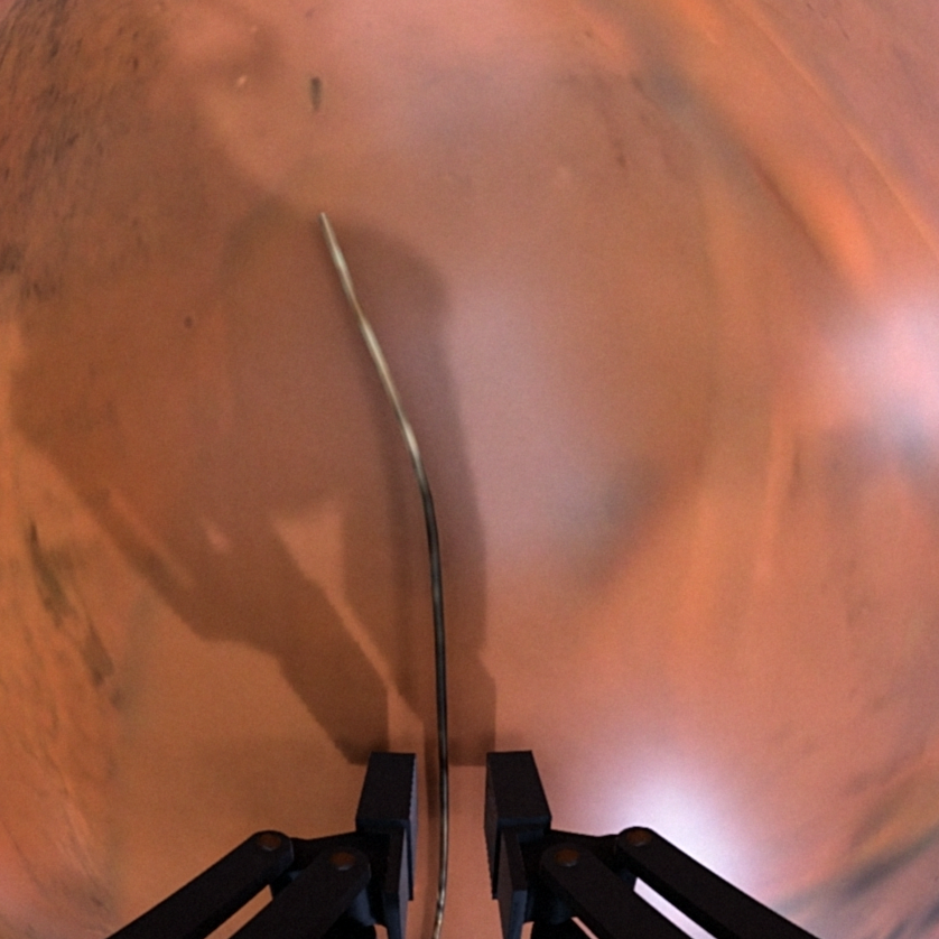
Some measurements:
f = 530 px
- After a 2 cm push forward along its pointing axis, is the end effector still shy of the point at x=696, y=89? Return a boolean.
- False
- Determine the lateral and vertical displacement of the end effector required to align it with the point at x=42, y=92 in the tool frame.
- 11.0 cm to the left, then 15.9 cm up.
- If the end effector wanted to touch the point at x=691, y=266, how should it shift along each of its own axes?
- 4.7 cm to the right, then 9.7 cm up, then 0.8 cm forward.
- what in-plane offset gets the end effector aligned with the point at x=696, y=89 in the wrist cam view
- 5.7 cm to the right, then 14.4 cm up.
